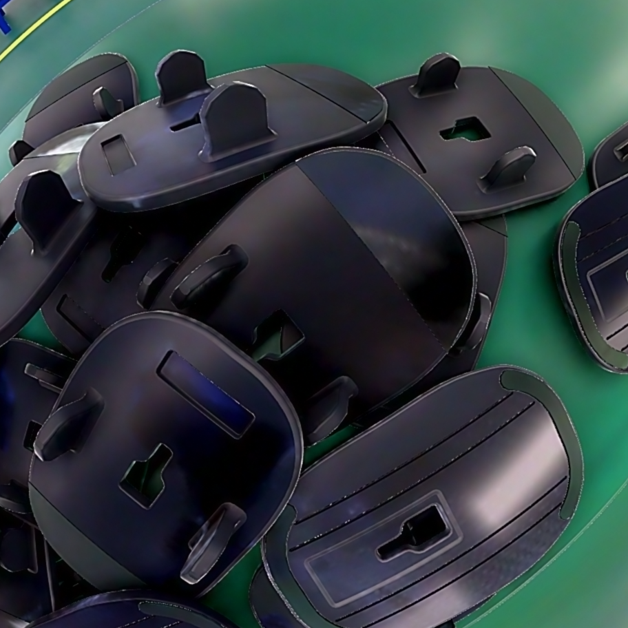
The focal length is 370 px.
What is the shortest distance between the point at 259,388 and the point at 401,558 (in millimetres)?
79

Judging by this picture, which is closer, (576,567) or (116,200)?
(116,200)

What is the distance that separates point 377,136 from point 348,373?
10.2cm

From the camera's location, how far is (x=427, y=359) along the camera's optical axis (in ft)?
0.395

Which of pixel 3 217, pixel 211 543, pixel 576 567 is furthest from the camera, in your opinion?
pixel 576 567

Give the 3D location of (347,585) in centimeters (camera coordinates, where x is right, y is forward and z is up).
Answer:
(1.3, 10.4, -9.5)

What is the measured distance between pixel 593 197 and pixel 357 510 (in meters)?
0.165

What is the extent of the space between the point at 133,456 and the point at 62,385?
0.057m

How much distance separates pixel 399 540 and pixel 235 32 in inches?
10.81

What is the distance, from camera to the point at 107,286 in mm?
147

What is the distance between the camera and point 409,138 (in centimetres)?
14.7

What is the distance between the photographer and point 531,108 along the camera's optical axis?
0.153m

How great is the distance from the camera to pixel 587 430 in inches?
5.66

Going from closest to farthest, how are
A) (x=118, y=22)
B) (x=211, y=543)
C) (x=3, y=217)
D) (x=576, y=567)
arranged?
(x=211, y=543), (x=3, y=217), (x=576, y=567), (x=118, y=22)

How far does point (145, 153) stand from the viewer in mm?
114

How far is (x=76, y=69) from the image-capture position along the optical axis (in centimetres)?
16.9

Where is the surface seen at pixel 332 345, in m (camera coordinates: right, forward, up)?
(0.006, 0.124, -0.011)

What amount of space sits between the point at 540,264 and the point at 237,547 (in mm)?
175

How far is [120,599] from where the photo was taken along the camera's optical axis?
9.2cm

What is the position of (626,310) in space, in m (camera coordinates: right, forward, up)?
(0.139, 0.123, 0.005)

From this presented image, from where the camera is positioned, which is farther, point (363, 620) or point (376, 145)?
point (376, 145)

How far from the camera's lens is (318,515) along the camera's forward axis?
111mm

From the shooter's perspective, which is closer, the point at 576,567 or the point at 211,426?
the point at 211,426
